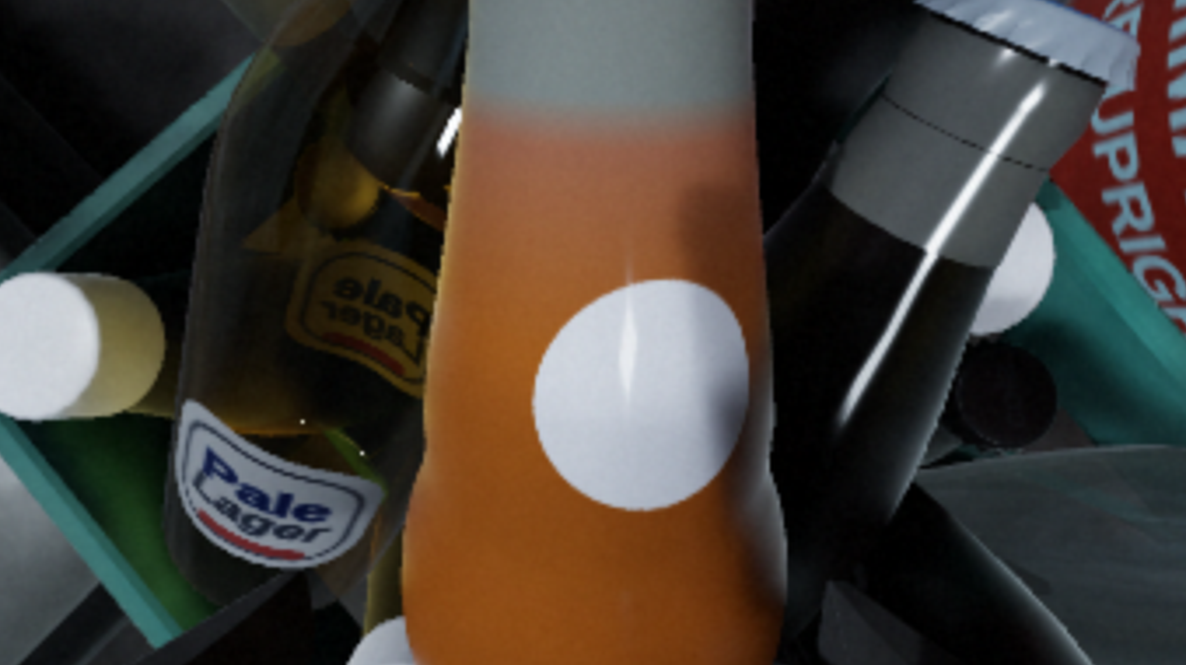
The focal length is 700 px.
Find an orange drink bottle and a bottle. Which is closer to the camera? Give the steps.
Orange drink bottle: pixel (586, 512), depth ~ 6.7 cm
Bottle: pixel (43, 369), depth ~ 14.0 cm
Comparison: 6.7 < 14.0
Closer to the camera: orange drink bottle
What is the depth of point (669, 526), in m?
0.069
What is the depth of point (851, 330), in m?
0.106
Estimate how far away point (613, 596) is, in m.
0.070
